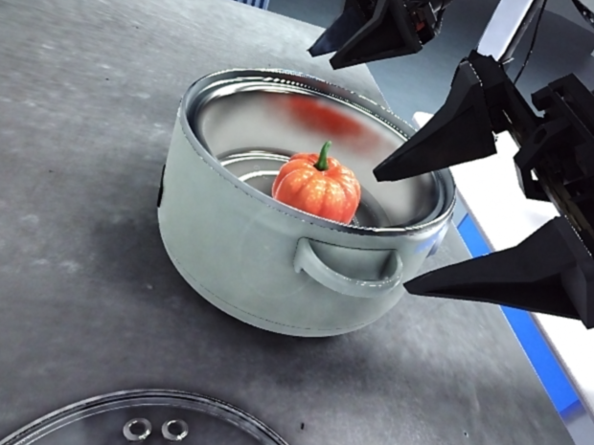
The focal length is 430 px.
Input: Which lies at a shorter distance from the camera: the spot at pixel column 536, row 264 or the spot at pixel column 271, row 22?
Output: spot at pixel column 536, row 264
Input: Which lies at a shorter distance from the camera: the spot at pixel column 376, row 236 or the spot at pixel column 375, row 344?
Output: spot at pixel column 376, row 236
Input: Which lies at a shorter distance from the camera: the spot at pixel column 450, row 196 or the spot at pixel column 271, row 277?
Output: spot at pixel column 271, row 277
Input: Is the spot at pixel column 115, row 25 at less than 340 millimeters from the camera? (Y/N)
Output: N
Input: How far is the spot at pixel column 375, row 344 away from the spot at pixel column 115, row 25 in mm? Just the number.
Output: 683
